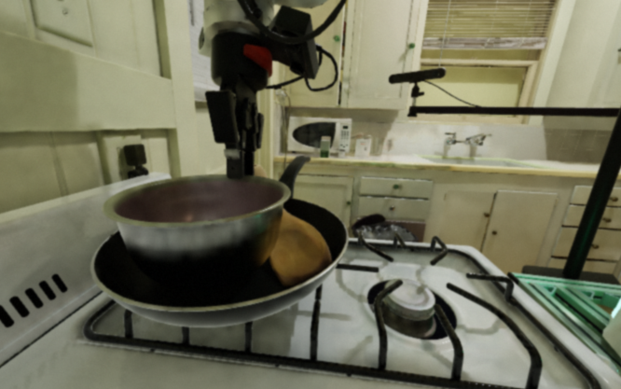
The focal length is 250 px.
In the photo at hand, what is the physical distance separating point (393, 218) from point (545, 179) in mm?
932

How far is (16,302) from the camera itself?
206 mm

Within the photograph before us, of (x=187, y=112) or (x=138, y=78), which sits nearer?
(x=138, y=78)

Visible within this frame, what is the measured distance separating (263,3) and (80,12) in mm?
248

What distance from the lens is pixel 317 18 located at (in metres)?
1.503

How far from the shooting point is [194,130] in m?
0.587

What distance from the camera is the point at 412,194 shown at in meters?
1.610

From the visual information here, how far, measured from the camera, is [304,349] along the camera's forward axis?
24.9cm

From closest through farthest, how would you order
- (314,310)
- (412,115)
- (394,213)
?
(314,310) < (412,115) < (394,213)

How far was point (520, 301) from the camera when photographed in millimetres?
294

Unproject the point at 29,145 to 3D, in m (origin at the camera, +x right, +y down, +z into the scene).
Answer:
(-0.323, -0.057, 0.271)

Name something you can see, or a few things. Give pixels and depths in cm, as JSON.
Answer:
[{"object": "silver bowl", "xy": [185, 218], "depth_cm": 32.1}, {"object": "drawer", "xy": [373, 204], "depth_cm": 164.4}, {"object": "stove grate", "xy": [456, 372], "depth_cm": 20.0}]

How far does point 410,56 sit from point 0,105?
185.8cm

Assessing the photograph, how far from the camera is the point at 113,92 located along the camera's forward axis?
0.354 m

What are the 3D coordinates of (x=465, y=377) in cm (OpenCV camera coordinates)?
(14.0, 16.5, 23.0)

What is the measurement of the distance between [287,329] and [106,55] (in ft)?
1.524

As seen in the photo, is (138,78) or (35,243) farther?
(138,78)

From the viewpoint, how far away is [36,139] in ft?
0.913
